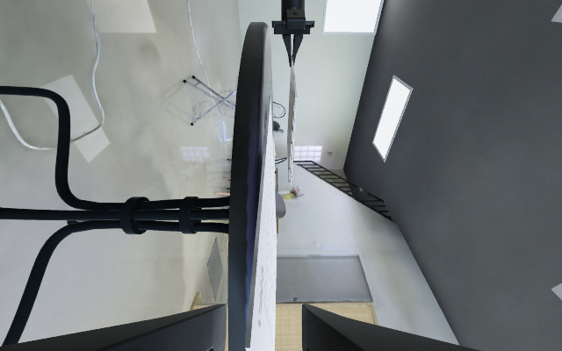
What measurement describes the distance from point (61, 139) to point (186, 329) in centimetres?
68.6

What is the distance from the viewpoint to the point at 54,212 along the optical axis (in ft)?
1.470

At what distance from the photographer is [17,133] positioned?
0.614 meters

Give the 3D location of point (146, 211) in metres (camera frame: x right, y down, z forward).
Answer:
(-0.280, 0.074, 0.462)

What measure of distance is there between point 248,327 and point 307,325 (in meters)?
0.035

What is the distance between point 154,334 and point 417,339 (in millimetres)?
41

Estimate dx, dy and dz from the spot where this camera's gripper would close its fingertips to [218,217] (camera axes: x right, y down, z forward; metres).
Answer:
(-0.123, 0.033, 0.376)

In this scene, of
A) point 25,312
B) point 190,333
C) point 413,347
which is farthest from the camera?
point 25,312

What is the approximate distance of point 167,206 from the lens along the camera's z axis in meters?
0.486

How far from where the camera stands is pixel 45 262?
46.1cm

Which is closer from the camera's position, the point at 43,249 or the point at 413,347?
the point at 413,347

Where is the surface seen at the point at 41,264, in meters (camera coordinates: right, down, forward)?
(-0.491, 0.183, 0.456)

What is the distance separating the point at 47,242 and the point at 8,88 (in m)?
0.405

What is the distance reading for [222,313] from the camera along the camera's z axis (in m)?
0.074

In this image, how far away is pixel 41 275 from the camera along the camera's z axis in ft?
1.500

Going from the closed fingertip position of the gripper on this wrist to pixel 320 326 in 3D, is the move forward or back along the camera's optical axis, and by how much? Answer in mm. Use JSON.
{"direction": "back", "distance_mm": 32}

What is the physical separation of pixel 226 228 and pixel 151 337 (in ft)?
1.500

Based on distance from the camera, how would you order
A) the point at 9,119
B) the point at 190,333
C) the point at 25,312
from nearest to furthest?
the point at 190,333
the point at 25,312
the point at 9,119

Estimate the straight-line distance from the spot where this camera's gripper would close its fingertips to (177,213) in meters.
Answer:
0.430

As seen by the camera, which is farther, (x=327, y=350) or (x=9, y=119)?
(x=9, y=119)

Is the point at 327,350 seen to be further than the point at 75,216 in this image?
No

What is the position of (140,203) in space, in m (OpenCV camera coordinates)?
(-0.305, 0.060, 0.481)

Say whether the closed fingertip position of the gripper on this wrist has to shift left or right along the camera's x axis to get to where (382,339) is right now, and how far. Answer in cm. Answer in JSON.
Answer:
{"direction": "right", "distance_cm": 2.0}

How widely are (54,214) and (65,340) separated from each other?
0.598 metres

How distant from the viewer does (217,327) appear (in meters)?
0.068

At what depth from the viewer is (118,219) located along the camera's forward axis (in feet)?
1.527

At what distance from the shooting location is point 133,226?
46.0 centimetres
